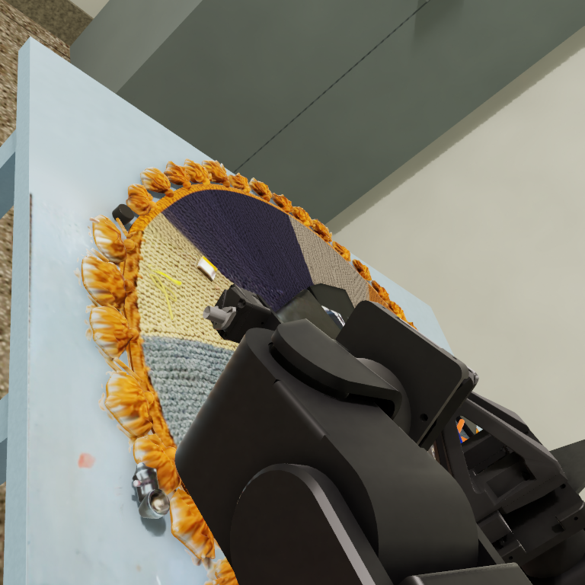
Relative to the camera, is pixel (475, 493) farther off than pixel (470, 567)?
Yes.
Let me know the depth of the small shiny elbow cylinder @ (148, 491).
It's 36.0cm away.
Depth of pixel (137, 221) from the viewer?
52.8cm from the camera.
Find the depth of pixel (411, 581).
Around 15.5cm.
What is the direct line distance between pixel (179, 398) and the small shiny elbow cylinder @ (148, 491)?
The distance is about 8.7cm.
